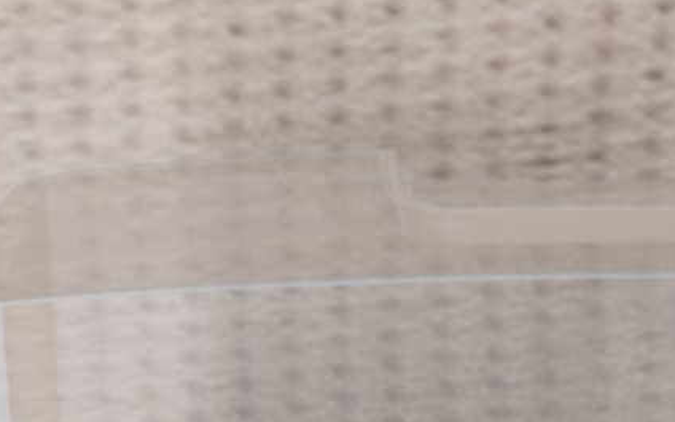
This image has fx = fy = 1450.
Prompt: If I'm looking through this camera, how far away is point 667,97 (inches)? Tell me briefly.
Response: Depth: 13 in.

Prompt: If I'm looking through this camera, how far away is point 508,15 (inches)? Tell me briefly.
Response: Depth: 12 in.

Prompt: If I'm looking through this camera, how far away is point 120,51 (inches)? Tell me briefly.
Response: Depth: 12 in.

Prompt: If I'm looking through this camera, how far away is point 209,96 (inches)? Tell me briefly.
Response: Depth: 13 in.

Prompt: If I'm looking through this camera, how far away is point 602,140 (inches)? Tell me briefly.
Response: Depth: 13 in.

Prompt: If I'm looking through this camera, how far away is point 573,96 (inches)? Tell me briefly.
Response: Depth: 13 in.

